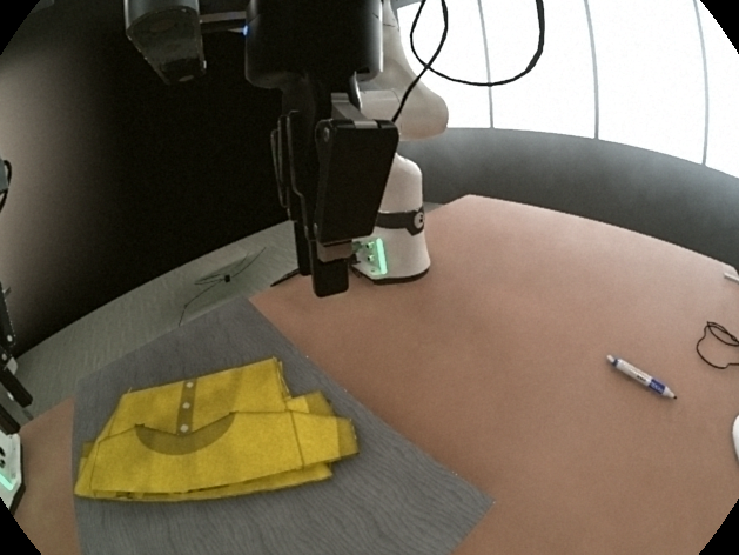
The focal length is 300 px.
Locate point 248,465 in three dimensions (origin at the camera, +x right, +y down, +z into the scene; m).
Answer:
(-0.103, 0.160, 0.204)

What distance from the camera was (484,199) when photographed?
117.8cm

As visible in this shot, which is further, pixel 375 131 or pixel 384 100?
pixel 384 100

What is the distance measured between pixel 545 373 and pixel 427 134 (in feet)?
1.59

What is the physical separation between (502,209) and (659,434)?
37.41 inches

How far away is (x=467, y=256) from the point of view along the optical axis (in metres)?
0.73

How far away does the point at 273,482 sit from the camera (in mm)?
197

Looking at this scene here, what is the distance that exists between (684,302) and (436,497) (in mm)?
739

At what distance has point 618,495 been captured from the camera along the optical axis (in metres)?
0.18

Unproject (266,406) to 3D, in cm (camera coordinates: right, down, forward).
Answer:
(-10.4, 13.0, 26.8)

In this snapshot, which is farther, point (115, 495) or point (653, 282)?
point (653, 282)

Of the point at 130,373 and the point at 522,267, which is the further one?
the point at 522,267

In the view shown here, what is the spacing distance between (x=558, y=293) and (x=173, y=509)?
71.0cm

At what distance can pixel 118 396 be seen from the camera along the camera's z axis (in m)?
0.28

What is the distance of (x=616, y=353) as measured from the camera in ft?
1.21

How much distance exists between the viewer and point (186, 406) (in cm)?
26.8

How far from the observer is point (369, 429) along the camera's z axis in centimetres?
25.1
